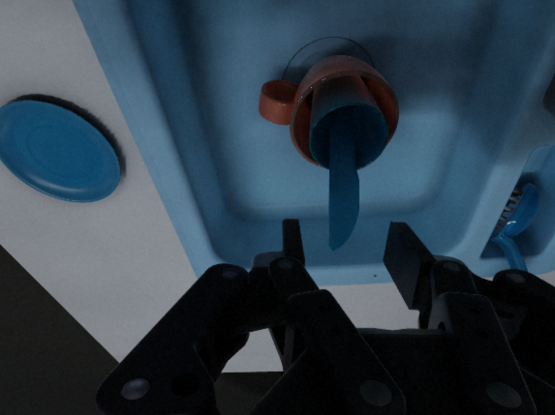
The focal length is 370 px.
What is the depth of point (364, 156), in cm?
20.6
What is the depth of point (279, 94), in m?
0.216
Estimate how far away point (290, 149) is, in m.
0.261
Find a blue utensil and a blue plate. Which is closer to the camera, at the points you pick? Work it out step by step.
Blue utensil: pixel (348, 203), depth ≈ 19.7 cm
Blue plate: pixel (65, 157), depth ≈ 30.9 cm
Compare the depths: 19.7 < 30.9
Answer: blue utensil
